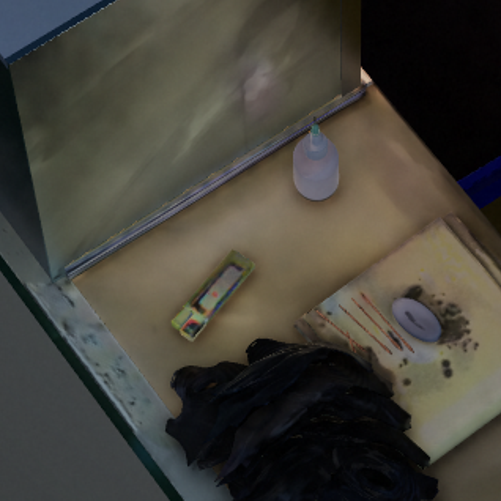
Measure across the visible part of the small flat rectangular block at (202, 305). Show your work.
Real size ≈ 9.0 cm
Endpoints: (180, 332), (244, 256)
Apparent size = √((244 − 180)² + (332 − 256)²) = 99 px
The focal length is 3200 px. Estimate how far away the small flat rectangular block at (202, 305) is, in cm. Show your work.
Depth = focal length × real size ÷ apparent size = 3200 × 9.0 ÷ 99 = 290.9 cm
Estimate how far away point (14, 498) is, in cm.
161.6
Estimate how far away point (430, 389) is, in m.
2.731
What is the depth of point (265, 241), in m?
2.822
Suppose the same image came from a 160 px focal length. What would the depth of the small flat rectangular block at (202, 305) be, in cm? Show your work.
Depth = focal length × real size ÷ apparent size = 160 × 9.0 ÷ 99 = 14.5 cm
